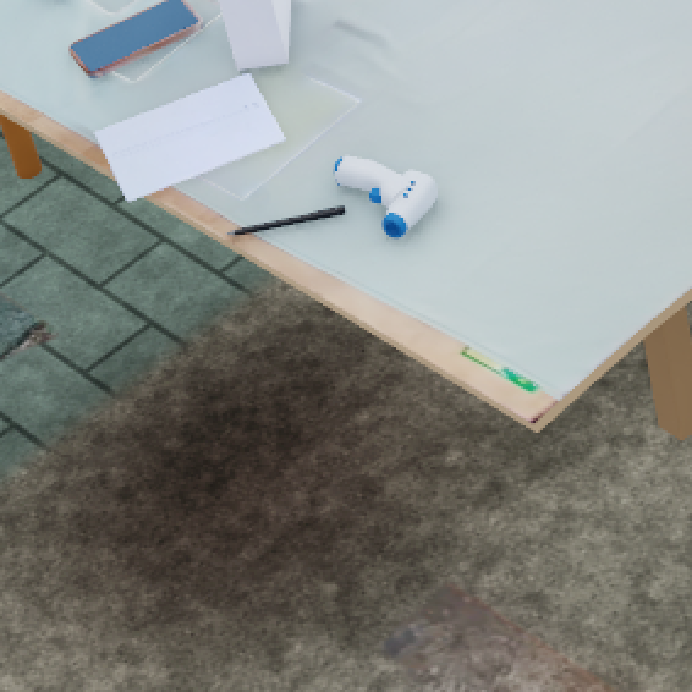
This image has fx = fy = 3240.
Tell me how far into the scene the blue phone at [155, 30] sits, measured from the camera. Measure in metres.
4.24

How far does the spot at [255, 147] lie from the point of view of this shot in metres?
4.04

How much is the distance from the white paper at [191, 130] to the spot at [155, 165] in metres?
0.07

